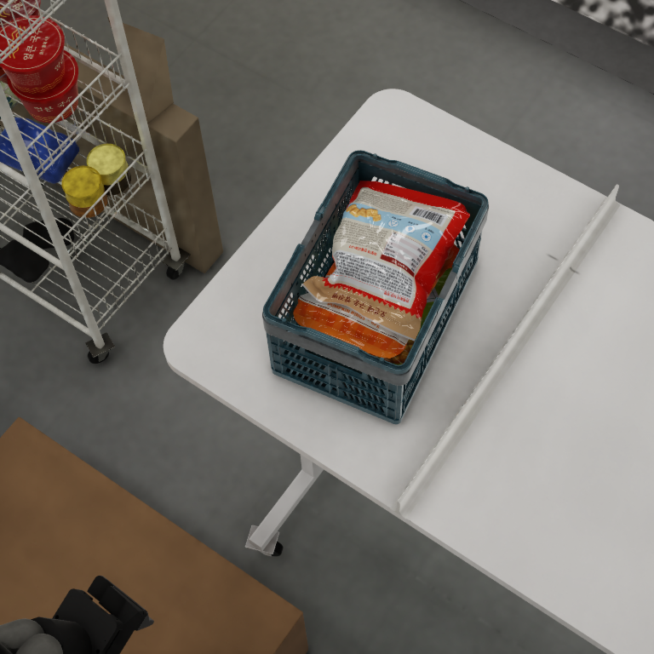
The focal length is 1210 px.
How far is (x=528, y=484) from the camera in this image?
5.261ft

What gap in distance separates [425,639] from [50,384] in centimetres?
92.9

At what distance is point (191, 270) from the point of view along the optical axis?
8.679 feet

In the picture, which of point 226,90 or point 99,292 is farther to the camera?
point 226,90

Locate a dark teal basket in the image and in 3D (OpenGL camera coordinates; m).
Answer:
(341, 377), at (0.019, -0.067, -1.607)

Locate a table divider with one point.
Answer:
(456,433)

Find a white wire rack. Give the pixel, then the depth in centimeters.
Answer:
(40, 66), 193.2 centimeters

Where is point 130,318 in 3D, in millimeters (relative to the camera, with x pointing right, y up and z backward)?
(-421, 19, -2592)

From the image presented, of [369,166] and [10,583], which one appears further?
[10,583]

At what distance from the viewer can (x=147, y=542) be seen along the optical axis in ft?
6.851

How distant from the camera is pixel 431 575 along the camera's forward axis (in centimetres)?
230.4

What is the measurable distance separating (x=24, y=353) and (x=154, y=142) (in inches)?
22.90

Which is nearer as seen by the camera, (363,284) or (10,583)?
(363,284)

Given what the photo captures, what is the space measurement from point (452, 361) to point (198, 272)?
1066 mm

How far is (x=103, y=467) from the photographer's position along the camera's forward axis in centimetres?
242.7

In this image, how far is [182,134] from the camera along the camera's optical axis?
7.336ft

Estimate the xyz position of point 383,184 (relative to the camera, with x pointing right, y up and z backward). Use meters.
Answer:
(0.079, 0.199, -1.684)

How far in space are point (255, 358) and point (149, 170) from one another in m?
0.736

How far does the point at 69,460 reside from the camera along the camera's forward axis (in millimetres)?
2166

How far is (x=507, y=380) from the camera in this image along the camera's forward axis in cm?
167.8
